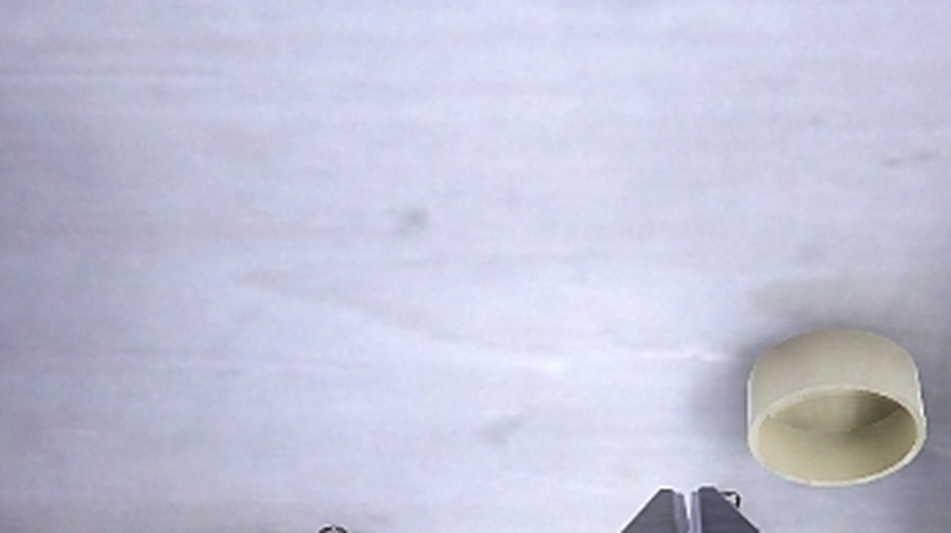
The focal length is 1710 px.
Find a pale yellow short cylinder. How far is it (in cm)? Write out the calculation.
Position in the image: (814, 388)
Edges: (747, 407), (922, 407)
Size in pixels = 922 - 747 = 175 px
Actual size ≈ 2.9 cm
Depth = focal length · actual size / size in pixels = 1710 · 2.9 / 175 = 28.3 cm
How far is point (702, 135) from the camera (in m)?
0.255
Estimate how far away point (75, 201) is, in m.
0.267
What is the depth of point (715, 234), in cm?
27.2
